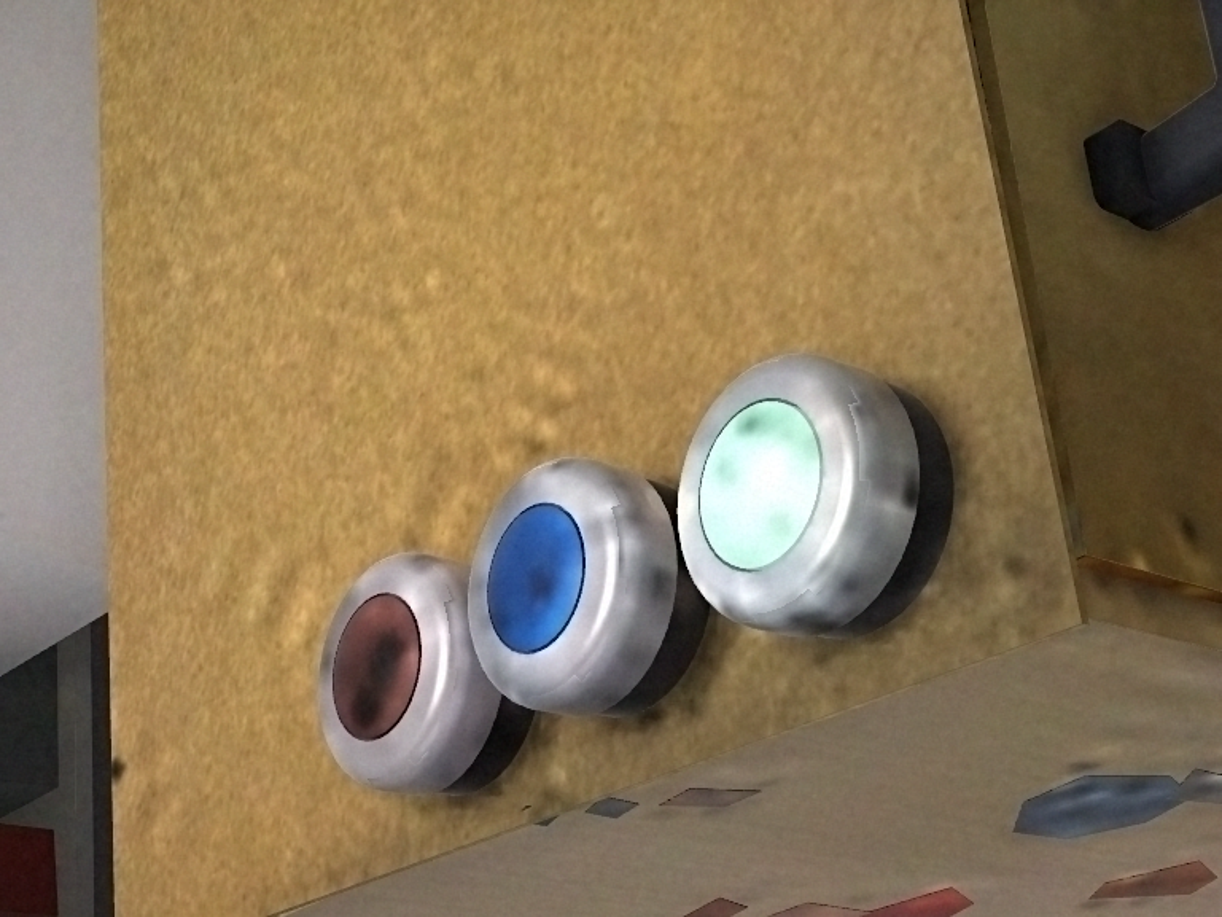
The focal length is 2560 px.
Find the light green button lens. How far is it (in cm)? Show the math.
Position in the image: (751, 507)
Edge pixels: (740, 568), (782, 403)
Size in the image = √((782 - 740)² + (568 - 403)²) = 170 px
Real size ≈ 4.4 cm
Distance from the camera = focal length × real size / size in the image = 2560 × 4.4 / 170 = 66.3 cm
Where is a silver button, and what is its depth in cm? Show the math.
Position in the image: (845, 543)
Edge pixels: (782, 634), (849, 364)
Size in the image = √((849 - 782)² + (634 - 364)²) = 278 px
Real size ≈ 7.1 cm
Distance from the camera = focal length × real size / size in the image = 2560 × 7.1 / 278 = 65.4 cm
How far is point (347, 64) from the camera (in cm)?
92.3
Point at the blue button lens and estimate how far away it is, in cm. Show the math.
Position in the image: (538, 551)
Edge pixels: (522, 651), (551, 506)
Size in the image = √((551 - 522)² + (651 - 506)²) = 148 px
Real size ≈ 4.1 cm
Distance from the camera = focal length × real size / size in the image = 2560 × 4.1 / 148 = 70.9 cm
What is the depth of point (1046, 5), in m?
0.743
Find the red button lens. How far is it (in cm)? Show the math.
Position in the image: (377, 678)
Edge pixels: (377, 597), (377, 738)
Size in the image = 738 - 597 = 141 px
Real size ≈ 4.3 cm
Distance from the camera = focal length × real size / size in the image = 2560 × 4.3 / 141 = 78.1 cm
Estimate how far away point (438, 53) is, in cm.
87.9
